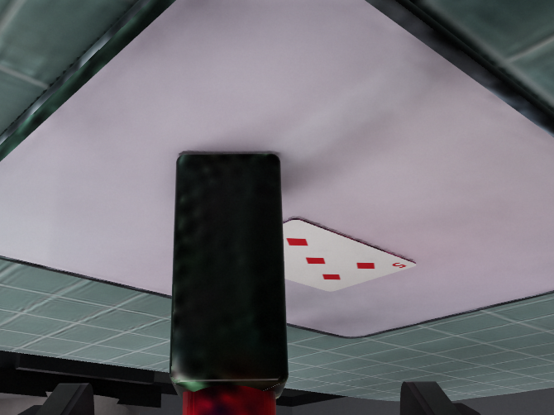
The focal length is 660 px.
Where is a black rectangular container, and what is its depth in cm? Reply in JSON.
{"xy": [245, 370], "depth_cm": 19.2}
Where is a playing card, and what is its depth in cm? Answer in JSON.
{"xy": [360, 260], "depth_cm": 31.4}
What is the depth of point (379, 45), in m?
0.170
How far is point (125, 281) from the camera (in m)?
0.346
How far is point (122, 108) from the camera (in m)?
0.196
